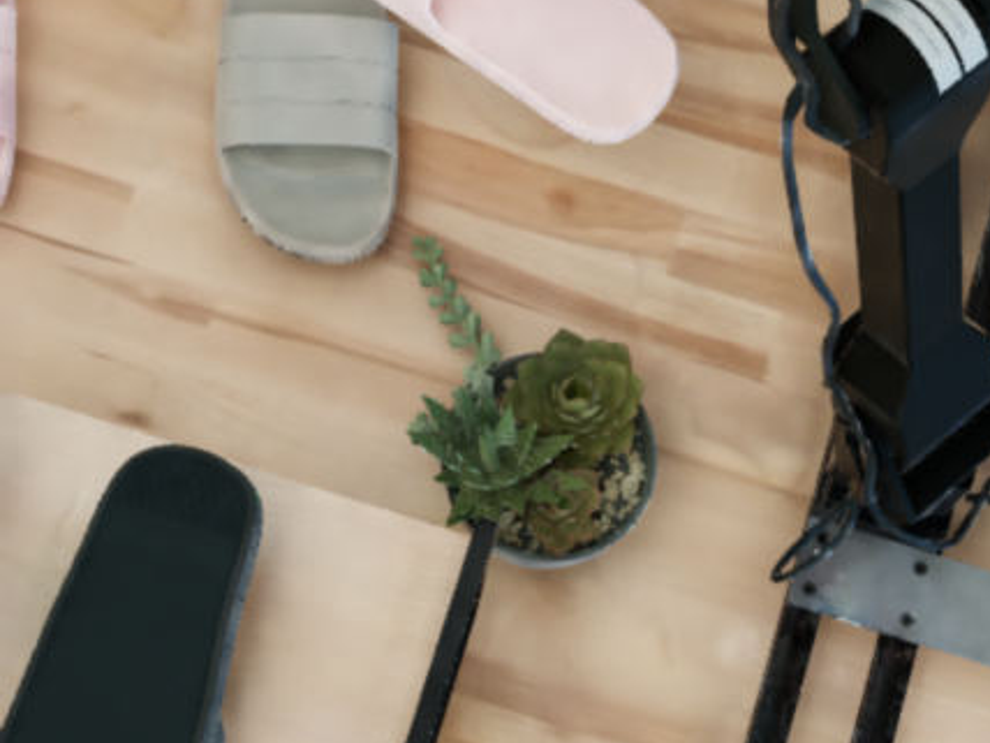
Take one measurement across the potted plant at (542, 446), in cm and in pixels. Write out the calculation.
Actual size ≈ 11.5 cm
Endpoints: (502, 361), (593, 555)
Size in pixels = √((593 − 502)² + (555 − 361)²) = 214 px
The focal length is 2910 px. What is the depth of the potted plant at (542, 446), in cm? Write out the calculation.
Depth = focal length × actual size ÷ size in pixels = 2910 × 11.5 ÷ 214 = 156.4 cm
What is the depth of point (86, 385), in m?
1.571
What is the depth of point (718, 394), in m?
1.609
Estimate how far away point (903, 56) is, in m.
1.226
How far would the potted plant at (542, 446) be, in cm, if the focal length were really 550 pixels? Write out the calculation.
Depth = focal length × actual size ÷ size in pixels = 550 × 11.5 ÷ 214 = 29.6 cm
